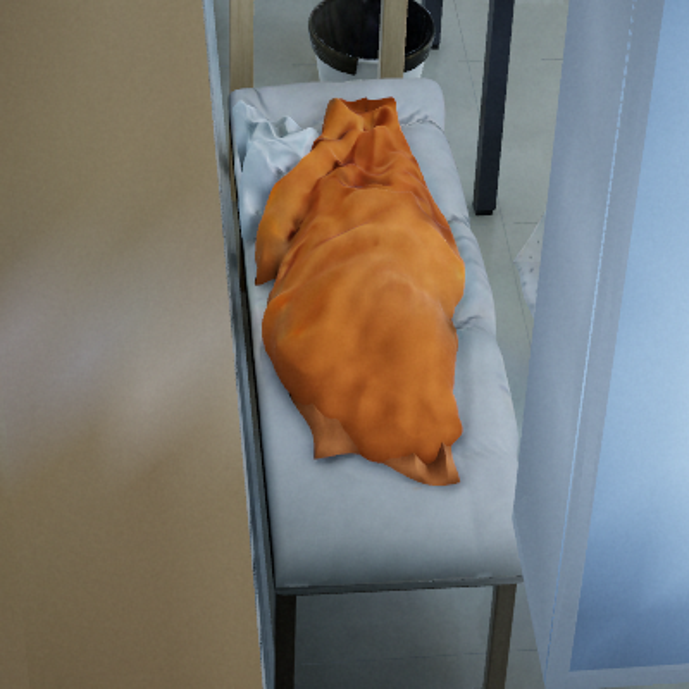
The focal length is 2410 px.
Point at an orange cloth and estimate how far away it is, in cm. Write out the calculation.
Pixel: (397, 274)
Endpoints: (272, 291), (463, 291)
Apparent span = 463 - 272 = 191 px
Physical span ≈ 33.5 cm
Depth = focal length · physical span / apparent span = 2410 · 33.5 / 191 = 422.7 cm
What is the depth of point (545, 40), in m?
5.746
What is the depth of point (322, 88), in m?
4.677
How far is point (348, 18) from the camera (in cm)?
537.4
